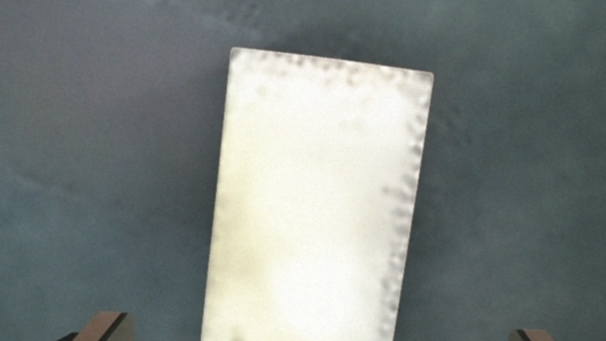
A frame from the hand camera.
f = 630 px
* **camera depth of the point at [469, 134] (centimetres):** 23.3
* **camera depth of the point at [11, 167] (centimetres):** 24.4
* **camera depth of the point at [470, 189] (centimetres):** 23.7
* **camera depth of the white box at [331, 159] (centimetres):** 18.5
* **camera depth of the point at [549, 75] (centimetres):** 22.8
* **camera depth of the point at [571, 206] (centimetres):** 23.6
